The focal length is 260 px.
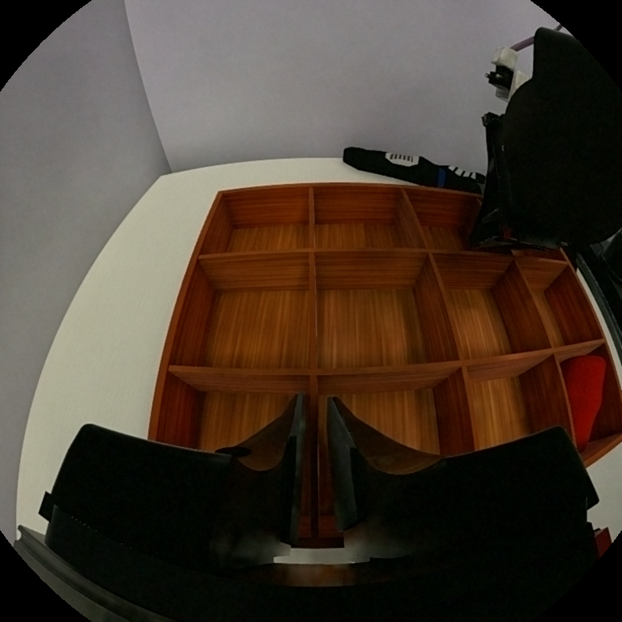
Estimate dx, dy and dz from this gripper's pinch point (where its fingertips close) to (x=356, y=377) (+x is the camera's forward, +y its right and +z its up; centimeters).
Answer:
(0.7, 2.1, 0.7)

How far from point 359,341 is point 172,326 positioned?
0.129 m

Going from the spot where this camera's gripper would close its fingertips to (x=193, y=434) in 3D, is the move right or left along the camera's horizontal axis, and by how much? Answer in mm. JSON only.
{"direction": "left", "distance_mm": 83}

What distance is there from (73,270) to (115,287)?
9.6 cm

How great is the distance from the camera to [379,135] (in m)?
0.387

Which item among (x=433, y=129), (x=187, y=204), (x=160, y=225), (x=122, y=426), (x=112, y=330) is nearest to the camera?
(x=122, y=426)

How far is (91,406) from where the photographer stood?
167mm

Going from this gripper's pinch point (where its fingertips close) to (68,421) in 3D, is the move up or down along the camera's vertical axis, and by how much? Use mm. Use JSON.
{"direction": "down", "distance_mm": 62}

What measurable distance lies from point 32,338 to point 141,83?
0.453m

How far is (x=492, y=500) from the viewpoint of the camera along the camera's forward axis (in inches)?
0.63

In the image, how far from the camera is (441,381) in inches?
5.89

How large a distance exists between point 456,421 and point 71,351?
1.148 ft

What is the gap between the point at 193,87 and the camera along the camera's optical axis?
302 millimetres

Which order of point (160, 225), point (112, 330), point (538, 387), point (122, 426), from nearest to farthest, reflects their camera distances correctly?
point (538, 387) → point (122, 426) → point (112, 330) → point (160, 225)

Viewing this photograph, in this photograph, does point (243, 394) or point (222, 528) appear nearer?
point (222, 528)

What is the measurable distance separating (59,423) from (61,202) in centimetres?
26.4

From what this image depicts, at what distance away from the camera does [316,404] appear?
121mm

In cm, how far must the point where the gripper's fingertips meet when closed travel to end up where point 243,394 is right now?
6.8

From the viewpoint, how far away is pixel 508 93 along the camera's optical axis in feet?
0.390

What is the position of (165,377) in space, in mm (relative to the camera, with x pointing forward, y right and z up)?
(129, -82, -38)

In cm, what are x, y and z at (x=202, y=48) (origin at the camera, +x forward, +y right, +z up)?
(24.3, -17.5, 42.2)

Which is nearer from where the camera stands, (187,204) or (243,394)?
(243,394)

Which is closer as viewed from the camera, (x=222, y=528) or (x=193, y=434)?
(x=222, y=528)

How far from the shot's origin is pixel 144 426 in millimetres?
161

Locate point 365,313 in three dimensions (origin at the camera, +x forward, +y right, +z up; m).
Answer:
(0.200, 0.042, -0.002)

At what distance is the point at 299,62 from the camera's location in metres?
0.281

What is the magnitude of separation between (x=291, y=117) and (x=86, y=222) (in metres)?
0.368
